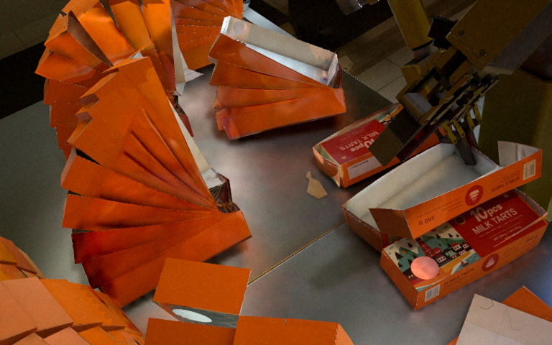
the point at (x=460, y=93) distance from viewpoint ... 0.44 m
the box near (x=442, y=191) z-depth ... 0.93 m
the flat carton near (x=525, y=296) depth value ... 0.77 m
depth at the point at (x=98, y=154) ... 0.76 m
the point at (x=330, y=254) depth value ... 0.89 m
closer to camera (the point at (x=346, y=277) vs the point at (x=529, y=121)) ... the point at (x=346, y=277)
